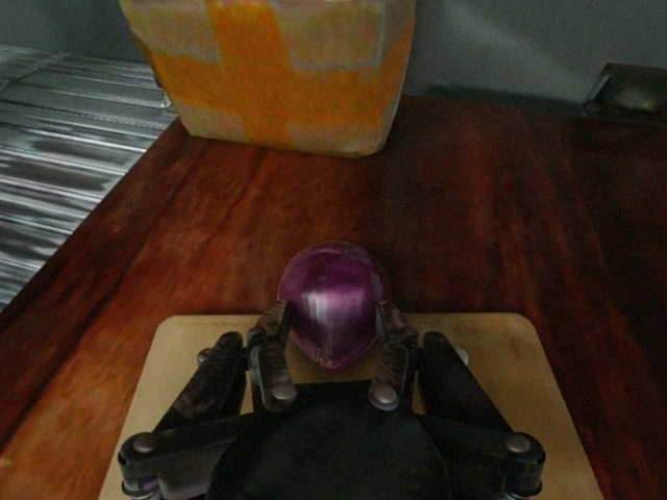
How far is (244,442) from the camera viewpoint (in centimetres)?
8.7

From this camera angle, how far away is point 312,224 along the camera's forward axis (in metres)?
0.287

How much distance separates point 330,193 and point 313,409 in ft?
0.777

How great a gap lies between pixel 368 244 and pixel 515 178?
0.170 meters

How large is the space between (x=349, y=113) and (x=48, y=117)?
0.362 m

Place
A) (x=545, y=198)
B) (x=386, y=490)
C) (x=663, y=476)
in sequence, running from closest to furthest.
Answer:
(x=386, y=490) → (x=663, y=476) → (x=545, y=198)

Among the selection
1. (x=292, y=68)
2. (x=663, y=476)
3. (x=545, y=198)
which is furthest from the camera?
(x=545, y=198)

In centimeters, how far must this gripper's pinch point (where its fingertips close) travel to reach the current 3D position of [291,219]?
11.6

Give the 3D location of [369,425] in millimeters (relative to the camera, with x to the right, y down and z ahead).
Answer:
(10, 47, 90)

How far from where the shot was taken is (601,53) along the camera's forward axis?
14.44 inches

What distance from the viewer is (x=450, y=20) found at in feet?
1.237

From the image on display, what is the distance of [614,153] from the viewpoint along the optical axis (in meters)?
0.350

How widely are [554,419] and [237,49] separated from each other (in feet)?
1.065

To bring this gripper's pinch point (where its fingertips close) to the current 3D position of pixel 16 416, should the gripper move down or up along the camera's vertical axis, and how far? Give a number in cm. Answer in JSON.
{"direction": "down", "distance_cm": 6.0}

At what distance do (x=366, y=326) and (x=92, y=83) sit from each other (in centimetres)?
49.7

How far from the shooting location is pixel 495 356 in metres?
0.197

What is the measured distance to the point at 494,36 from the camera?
0.379 m

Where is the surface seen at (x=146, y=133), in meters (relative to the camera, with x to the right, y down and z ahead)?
(-0.208, -0.129, 0.372)

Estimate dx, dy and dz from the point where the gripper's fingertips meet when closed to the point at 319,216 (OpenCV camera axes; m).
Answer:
(-0.012, -0.066, 0.093)

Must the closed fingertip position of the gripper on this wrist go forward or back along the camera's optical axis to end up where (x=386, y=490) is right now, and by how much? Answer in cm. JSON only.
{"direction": "back", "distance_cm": 12.7}

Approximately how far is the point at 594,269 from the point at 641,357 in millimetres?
70

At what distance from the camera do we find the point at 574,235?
0.919ft

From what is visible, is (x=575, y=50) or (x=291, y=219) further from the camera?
(x=575, y=50)

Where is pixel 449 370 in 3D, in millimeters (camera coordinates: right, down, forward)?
(44, 46, 128)

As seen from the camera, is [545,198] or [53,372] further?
[545,198]

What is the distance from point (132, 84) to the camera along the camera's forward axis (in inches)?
17.38

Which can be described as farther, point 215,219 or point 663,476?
point 215,219
